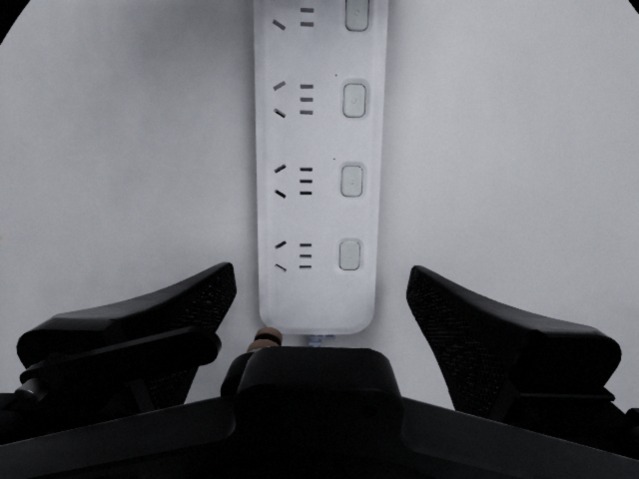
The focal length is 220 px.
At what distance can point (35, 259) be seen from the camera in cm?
15.3

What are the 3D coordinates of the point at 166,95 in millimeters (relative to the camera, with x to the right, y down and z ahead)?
(-99, -93, 142)

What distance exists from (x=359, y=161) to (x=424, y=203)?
0.206 feet

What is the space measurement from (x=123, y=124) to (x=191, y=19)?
78mm

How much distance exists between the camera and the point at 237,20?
13.7 cm

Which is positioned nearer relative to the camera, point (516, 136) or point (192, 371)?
point (192, 371)

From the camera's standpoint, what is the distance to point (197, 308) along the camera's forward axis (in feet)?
0.297

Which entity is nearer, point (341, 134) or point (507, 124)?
point (341, 134)

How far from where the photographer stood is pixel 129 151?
0.477ft

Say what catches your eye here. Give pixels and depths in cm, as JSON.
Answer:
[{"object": "white power strip", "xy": [312, 226], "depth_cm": 12.4}]

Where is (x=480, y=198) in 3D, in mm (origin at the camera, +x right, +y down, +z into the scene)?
(112, -29, 153)

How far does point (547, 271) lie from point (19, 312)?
381 millimetres

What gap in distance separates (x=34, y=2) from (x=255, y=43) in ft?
0.483

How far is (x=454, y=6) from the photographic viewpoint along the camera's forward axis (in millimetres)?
138

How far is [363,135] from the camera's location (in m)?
0.119

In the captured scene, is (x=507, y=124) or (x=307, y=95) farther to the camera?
(x=507, y=124)

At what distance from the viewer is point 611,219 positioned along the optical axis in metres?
0.156

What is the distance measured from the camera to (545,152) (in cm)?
15.0
